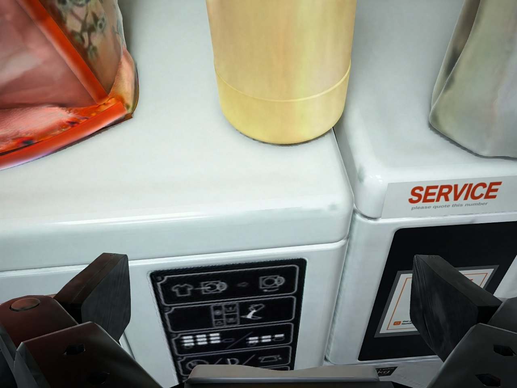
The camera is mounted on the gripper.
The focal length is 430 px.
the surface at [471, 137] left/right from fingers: 134 mm to the right
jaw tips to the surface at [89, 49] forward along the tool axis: 170 mm
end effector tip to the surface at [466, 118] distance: 195 mm
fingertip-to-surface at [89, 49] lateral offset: 120 mm to the left
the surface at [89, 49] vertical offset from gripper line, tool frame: 97 mm up
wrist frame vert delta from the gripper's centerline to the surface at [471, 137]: 38 mm up
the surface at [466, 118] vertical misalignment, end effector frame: 50 mm up
